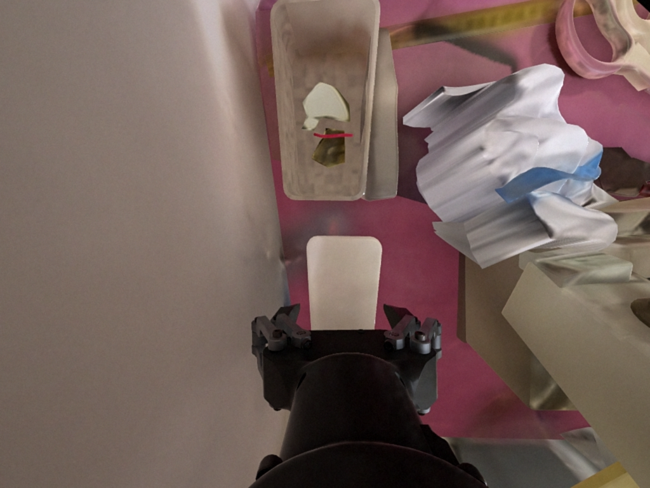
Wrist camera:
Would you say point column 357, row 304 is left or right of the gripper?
right

